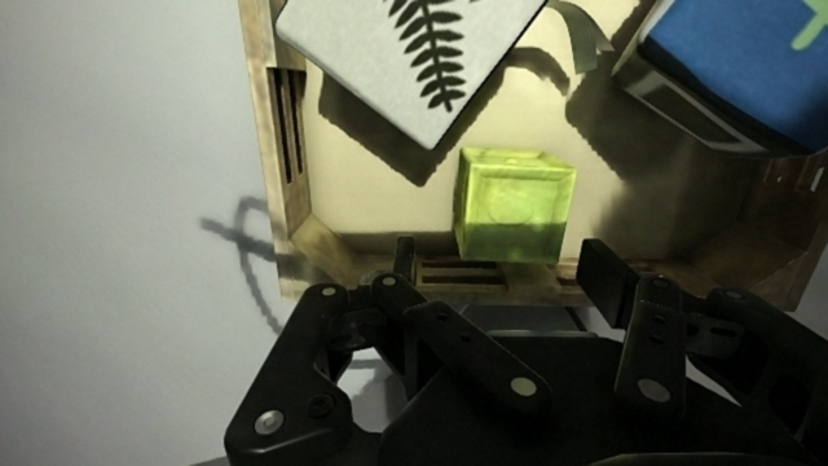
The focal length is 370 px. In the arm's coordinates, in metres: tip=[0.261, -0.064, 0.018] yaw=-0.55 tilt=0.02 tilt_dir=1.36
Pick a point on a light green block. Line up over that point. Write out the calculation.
Light green block: pixel (536, 206)
Spot straight below the gripper: (482, 227)
Gap right in the picture ~ 0.026 m
Gap up in the picture ~ 0.013 m
Picture right, in the arm's axes = (cos(yaw), sin(yaw)) = (cos(-0.55), sin(-0.55)) = (0.853, -0.523)
Picture up, in the arm's axes = (-sin(yaw), cos(yaw)) = (0.523, 0.853)
Move = gap right * picture right + gap up * picture up = 0.026 * (0.853, -0.523) + 0.013 * (0.523, 0.853) = (0.029, -0.003) m
New position = tip + move = (0.261, -0.064) + (0.029, -0.003) = (0.290, -0.067) m
Length of the move = sqrt(0.029**2 + (-0.003)**2) = 0.029 m
Lined up before moving (within 0.02 m)? 0.029 >= 0.02, so no
